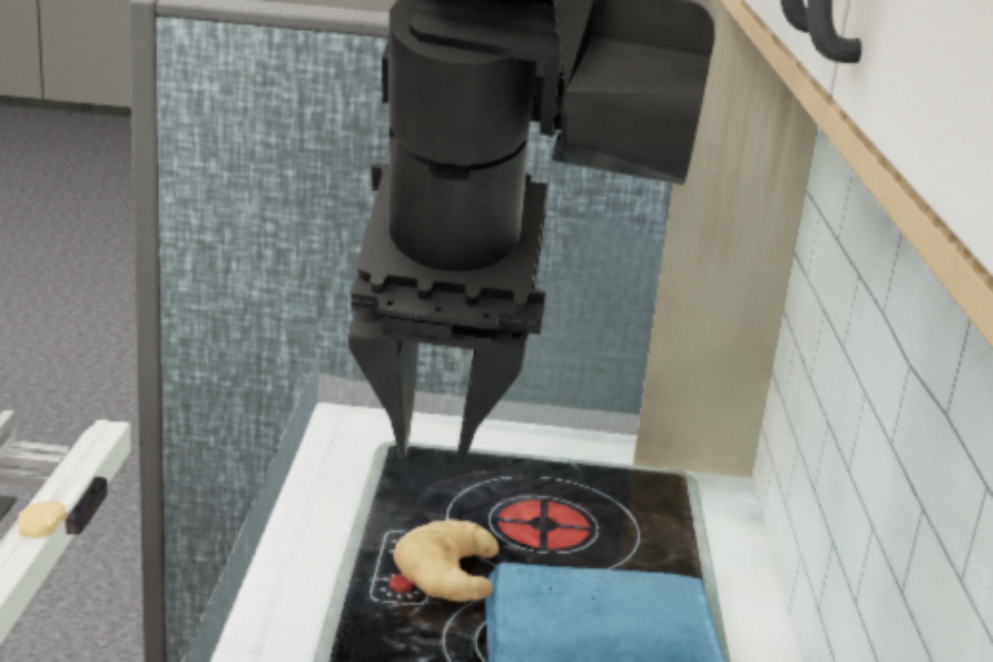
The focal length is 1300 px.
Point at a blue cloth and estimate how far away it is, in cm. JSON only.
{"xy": [650, 655], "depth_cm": 60.5}
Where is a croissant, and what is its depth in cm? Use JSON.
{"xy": [436, 567], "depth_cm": 64.1}
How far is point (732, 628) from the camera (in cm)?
65.2
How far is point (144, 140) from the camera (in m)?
0.867
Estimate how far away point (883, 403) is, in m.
0.539
